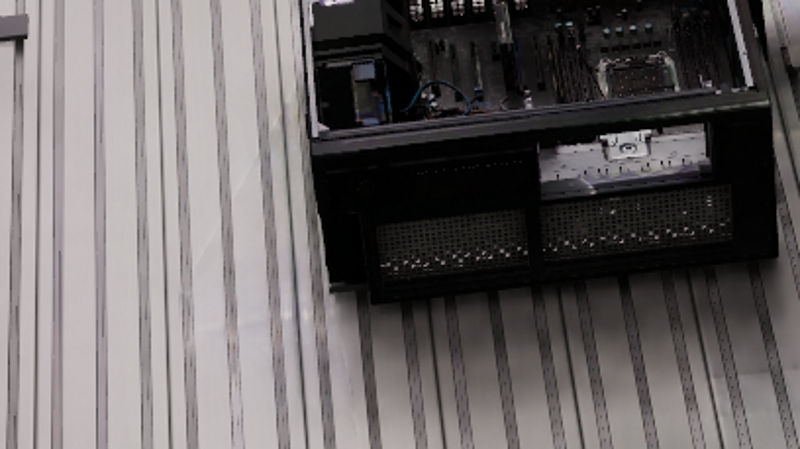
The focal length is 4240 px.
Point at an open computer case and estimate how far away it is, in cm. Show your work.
Location: (600, 77)
Edges: (306, 104), (758, 51)
Span in pixels = √((758 − 306)² + (104 − 51)²) = 455 px
Physical span ≈ 41.8 cm
Distance from the camera = focal length × physical span ÷ span in pixels = 4240 × 41.8 ÷ 455 = 389.5 cm
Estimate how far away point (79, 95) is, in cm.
420.8
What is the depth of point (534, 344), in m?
3.826
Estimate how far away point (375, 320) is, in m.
3.871
